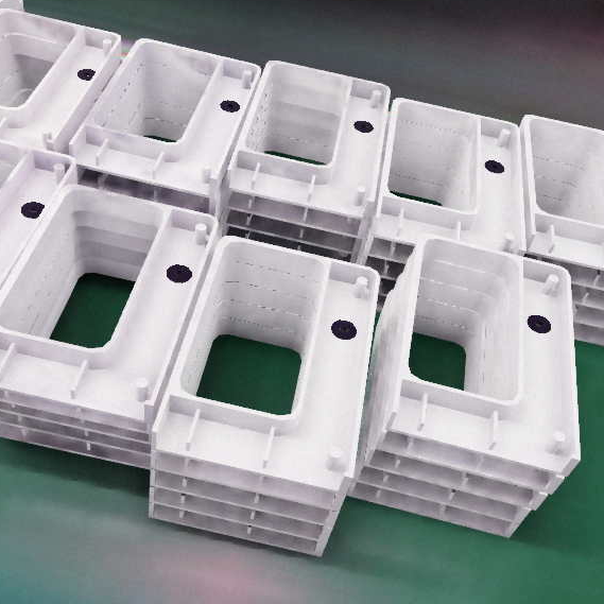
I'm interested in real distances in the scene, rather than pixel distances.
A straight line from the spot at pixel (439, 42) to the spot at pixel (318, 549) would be 41 centimeters long.
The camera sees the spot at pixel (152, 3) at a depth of 54 centimeters.
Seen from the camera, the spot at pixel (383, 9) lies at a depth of 58 centimeters.
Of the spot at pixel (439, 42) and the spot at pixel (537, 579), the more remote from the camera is the spot at pixel (439, 42).
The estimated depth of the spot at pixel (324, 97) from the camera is 41 centimeters.
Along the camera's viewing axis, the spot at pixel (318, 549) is 27 centimeters out.
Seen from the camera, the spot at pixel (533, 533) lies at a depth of 30 centimeters.
